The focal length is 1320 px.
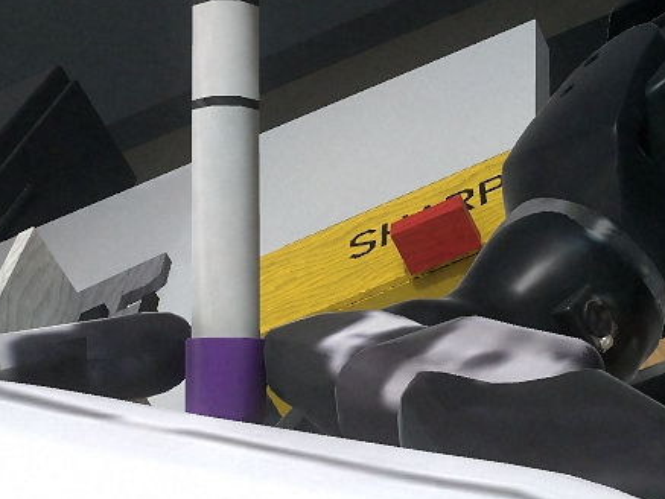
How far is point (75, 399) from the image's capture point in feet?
0.405

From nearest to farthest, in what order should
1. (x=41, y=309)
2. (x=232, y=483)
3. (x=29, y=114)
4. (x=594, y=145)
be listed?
(x=232, y=483) → (x=594, y=145) → (x=41, y=309) → (x=29, y=114)

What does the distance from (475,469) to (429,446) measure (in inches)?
1.66

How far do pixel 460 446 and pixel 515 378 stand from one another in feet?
0.063

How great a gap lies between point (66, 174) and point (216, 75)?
182.3cm

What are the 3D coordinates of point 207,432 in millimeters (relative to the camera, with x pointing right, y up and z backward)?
(-11, -16, -113)

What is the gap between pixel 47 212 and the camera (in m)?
1.896

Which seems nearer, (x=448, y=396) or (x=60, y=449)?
(x=60, y=449)

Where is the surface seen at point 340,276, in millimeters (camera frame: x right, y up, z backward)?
(4, -12, -621)

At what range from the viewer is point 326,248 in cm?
65.4

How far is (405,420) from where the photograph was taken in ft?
0.501

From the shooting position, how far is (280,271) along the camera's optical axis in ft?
2.155

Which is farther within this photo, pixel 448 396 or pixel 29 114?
pixel 29 114

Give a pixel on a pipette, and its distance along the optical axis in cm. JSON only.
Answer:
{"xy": [216, 87], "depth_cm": 19.4}

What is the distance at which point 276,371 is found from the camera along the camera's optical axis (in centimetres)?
18.8

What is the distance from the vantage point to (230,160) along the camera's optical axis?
0.193 meters

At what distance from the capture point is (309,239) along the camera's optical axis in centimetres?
67.3

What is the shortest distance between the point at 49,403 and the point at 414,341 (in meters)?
0.062
